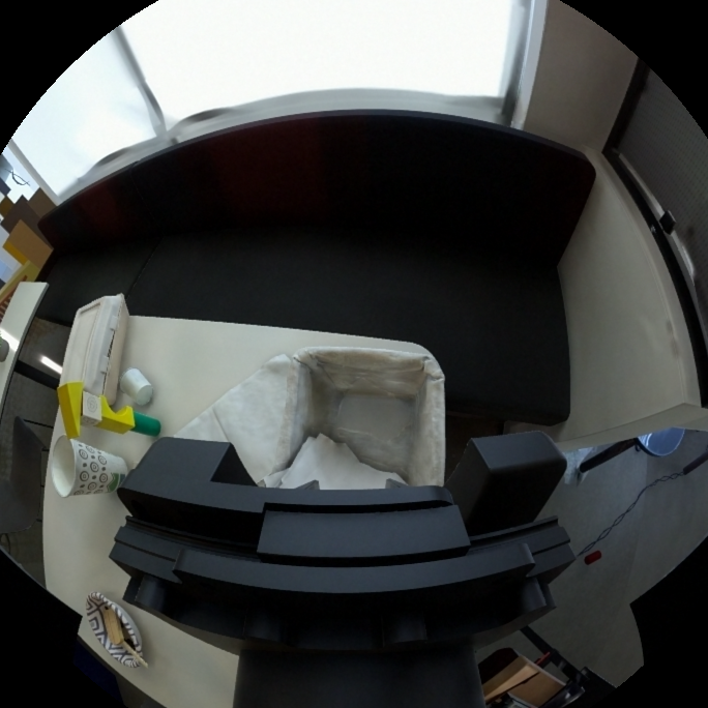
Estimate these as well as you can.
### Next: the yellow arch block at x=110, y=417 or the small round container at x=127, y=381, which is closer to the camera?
The yellow arch block is in front.

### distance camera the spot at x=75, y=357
Around 33.8 cm.

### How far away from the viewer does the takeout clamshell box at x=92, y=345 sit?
Depth: 33.5 cm.

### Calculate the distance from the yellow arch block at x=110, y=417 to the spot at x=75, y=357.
It's about 23.5 cm.

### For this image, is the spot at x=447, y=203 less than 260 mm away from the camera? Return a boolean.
false

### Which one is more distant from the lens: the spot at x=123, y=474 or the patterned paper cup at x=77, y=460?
The spot at x=123, y=474 is further away.

